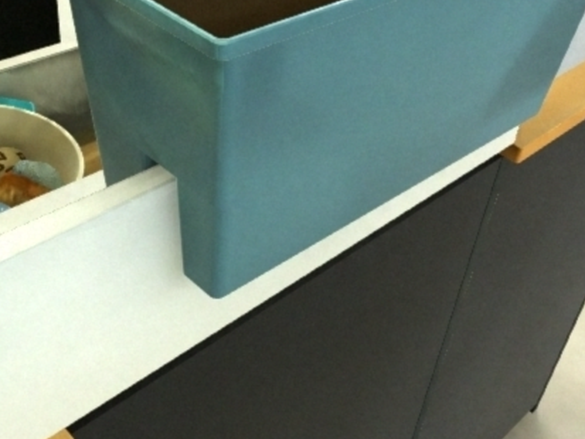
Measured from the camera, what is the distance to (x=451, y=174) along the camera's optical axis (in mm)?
467

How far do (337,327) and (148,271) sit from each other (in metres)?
0.190

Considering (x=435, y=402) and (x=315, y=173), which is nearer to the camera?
(x=315, y=173)

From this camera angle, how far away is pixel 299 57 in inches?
9.95

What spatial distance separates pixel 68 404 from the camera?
1.028 feet

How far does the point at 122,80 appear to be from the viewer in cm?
28.0

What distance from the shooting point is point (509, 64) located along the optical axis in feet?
1.224

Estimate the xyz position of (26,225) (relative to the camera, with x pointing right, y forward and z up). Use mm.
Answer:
(-86, 262, -2)

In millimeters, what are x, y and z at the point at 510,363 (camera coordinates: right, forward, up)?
(225, 842, -148)

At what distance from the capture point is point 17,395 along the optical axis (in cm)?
28.8

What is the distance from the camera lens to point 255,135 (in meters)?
0.260

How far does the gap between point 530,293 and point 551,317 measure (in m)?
0.136

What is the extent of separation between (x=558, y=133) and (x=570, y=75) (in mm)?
72

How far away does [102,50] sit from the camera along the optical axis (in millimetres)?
281

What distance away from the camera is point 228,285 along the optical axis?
30.6 cm

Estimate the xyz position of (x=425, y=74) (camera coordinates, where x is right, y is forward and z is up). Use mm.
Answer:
(53, 320, 58)

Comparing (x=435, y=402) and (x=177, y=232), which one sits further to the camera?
(x=435, y=402)

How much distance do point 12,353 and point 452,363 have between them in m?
0.476

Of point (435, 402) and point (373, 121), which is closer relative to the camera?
point (373, 121)

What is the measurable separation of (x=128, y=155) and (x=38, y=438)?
113 millimetres

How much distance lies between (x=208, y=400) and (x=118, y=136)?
0.158 metres
